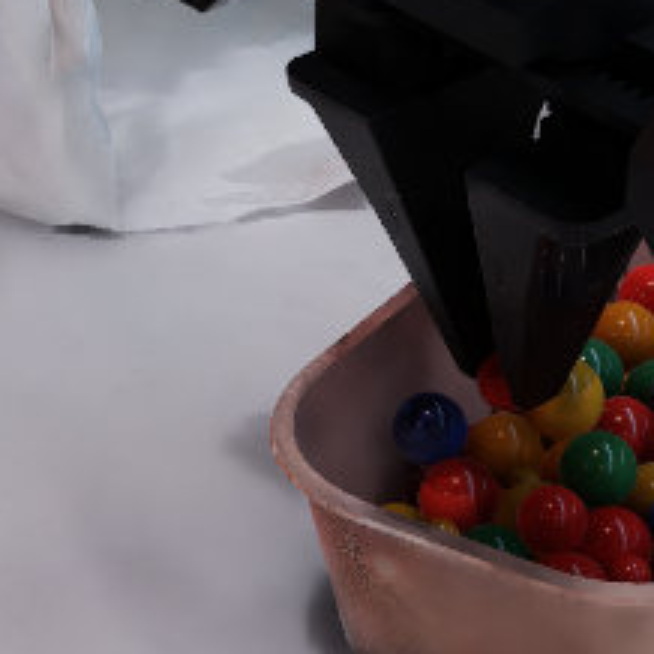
Distance of the blue bead at 418,421 from the lens in centimeters? Leave out the unit.
59.1
I'd like the distance from the camera to point 484,631. (in centimeters) Leave out the unit.
53.9
Is the camera closer to point 574,226 than to point 271,391?
yep
how much behind point 376,46 is point 106,79
(in centimeters) Leave out the unit.
28.2
Quick one: depth of point 22,484 in centimeters? Leave out the unit.
63.7
For this image, determine the depth of point 67,319. (in centimeters) Leave out the unit.
70.0
What's the straight distance from point 271,391 over to the blue bead at 418,421 in centimeters? Leave out the unit.
8.4
